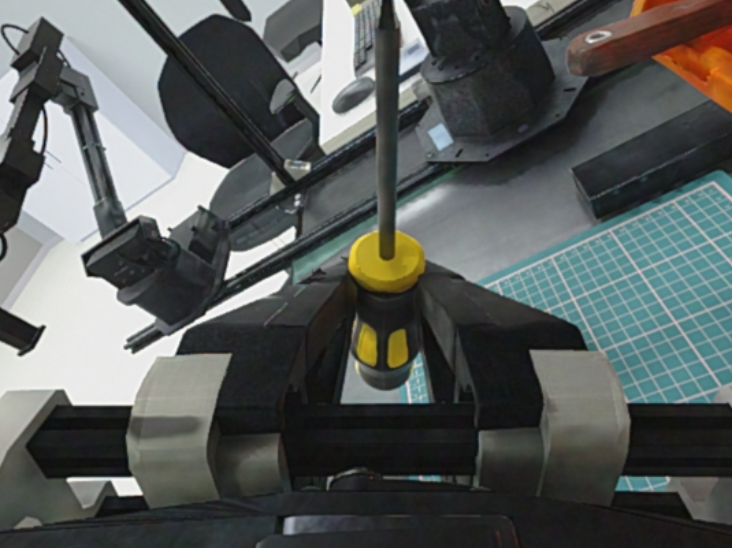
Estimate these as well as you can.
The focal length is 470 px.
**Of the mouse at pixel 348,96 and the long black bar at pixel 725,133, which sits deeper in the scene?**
the mouse

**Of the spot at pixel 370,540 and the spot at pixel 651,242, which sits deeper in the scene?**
the spot at pixel 651,242

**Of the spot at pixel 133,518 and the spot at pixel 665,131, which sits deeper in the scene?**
the spot at pixel 665,131

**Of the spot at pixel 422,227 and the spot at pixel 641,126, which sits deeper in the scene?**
the spot at pixel 422,227

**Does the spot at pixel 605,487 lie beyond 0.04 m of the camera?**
yes

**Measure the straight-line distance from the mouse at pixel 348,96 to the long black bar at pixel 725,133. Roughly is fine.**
0.64 m

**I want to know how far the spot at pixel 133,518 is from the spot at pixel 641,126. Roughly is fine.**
0.49 m

